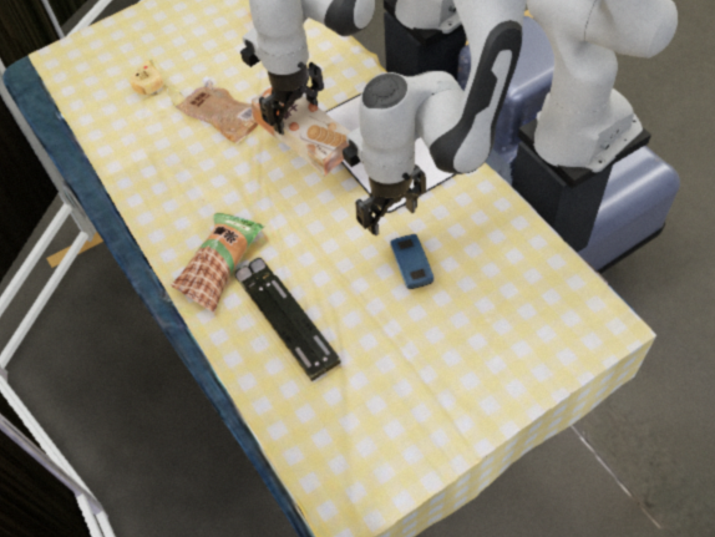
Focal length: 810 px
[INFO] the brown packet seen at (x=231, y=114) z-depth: 1.75 meters.
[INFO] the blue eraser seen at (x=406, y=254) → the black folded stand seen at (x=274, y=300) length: 0.26 meters.
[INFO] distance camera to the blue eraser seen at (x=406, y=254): 1.51 meters.
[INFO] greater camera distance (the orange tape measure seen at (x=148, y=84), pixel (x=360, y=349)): The orange tape measure seen at (x=148, y=84).
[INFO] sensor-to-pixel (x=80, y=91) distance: 1.83 meters.
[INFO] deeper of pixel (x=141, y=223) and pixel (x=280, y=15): Pixel (x=141, y=223).
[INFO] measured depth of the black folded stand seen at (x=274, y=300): 1.48 meters.
